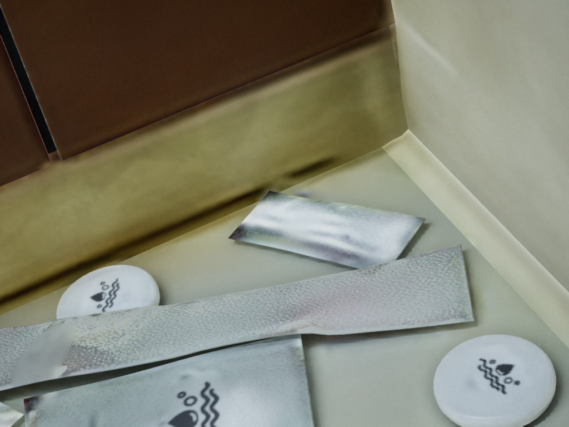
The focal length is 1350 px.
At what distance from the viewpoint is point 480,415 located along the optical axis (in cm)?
46.5

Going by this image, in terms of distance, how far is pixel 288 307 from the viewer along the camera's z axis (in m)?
0.523

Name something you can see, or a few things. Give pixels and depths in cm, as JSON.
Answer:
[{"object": "long packet", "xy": [324, 298], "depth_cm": 52.3}, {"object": "shiny packet", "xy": [335, 243], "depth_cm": 55.4}, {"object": "soap", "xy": [493, 377], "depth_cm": 47.7}]

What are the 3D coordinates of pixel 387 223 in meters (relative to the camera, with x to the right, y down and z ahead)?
(0.042, 0.004, 0.557)

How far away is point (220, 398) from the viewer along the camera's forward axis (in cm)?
49.6

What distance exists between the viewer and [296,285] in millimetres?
534

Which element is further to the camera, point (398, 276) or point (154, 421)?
point (398, 276)

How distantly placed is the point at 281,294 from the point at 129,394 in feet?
0.232

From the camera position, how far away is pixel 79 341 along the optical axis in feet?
1.739

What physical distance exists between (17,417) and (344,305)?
133 millimetres

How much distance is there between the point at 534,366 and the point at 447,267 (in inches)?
2.65

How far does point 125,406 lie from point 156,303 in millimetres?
57

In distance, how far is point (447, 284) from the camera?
1.714 feet

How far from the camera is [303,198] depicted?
1.920 ft

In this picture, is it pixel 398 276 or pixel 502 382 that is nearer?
pixel 502 382

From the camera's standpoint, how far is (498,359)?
1.585ft

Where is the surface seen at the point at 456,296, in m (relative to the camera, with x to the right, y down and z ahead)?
(0.066, 0.032, 0.517)
